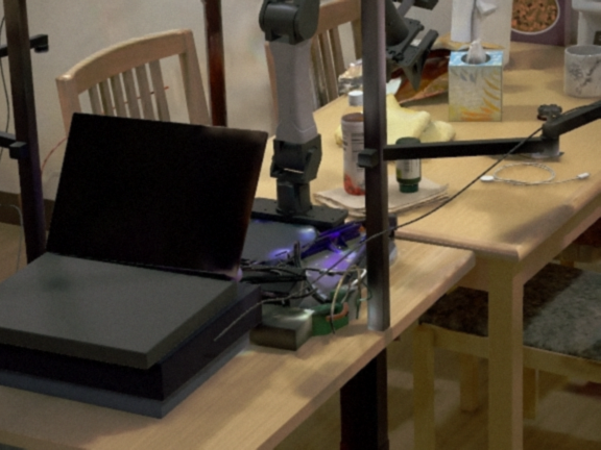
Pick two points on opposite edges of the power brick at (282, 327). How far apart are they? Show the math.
Real size ≈ 9.5 cm
Opposite edges: (257, 324), (311, 331)
Size in the image = √((311 − 257)² + (331 − 324)²) = 54 px
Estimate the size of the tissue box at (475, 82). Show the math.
Real size ≈ 18.1 cm
Opposite edges: (475, 39), (475, 121)
Size in the image = 121 − 39 = 82 px
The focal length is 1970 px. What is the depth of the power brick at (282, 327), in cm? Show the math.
Depth = focal length × real size / size in the image = 1970 × 9.5 / 54 = 346.6 cm
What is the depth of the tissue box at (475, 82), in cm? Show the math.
Depth = focal length × real size / size in the image = 1970 × 18.1 / 82 = 434.8 cm
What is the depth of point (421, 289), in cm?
344.8
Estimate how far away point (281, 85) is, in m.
3.60
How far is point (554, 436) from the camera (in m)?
4.58
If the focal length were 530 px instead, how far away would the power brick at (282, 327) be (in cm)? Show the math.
Depth = focal length × real size / size in the image = 530 × 9.5 / 54 = 93.2 cm
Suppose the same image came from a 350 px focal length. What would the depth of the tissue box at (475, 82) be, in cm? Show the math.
Depth = focal length × real size / size in the image = 350 × 18.1 / 82 = 77.3 cm
